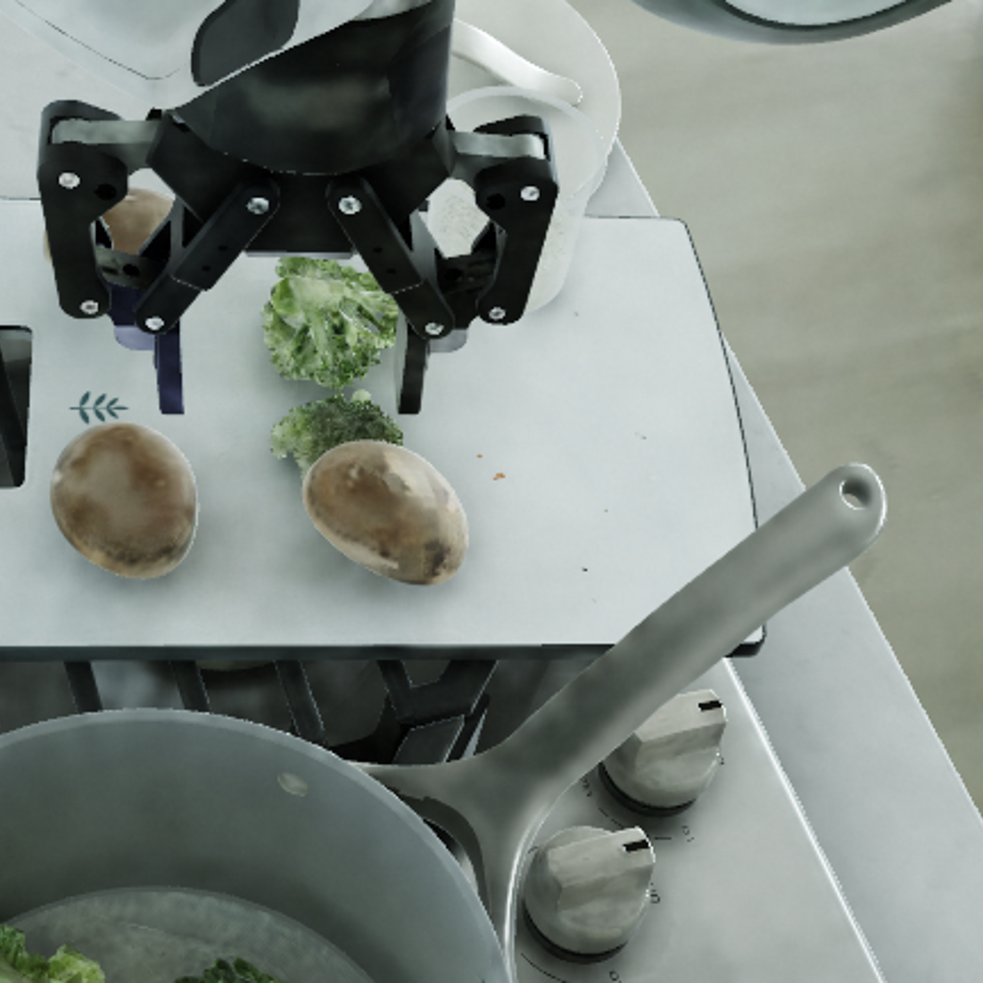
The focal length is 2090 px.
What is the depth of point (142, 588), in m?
0.742
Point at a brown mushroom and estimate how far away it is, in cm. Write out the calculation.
Pixel: (128, 506)
Endpoints: (124, 421), (124, 575)
Span in the image = 575 - 421 = 154 px
True span ≈ 5.4 cm
Depth = focal length · true span / span in the image = 2090 · 5.4 / 154 = 73.3 cm
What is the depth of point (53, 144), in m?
0.557
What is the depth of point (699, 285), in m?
0.871
